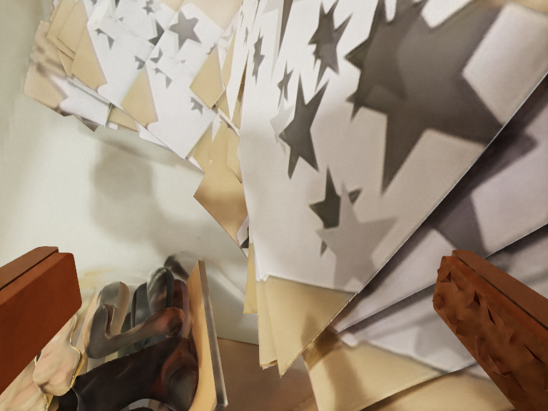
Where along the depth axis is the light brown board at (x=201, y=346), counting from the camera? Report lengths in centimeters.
62 cm

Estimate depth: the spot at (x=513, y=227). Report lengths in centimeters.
9 cm

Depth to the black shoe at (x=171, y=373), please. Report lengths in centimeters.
59 cm

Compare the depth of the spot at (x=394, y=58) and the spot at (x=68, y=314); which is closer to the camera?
The spot at (x=68, y=314)

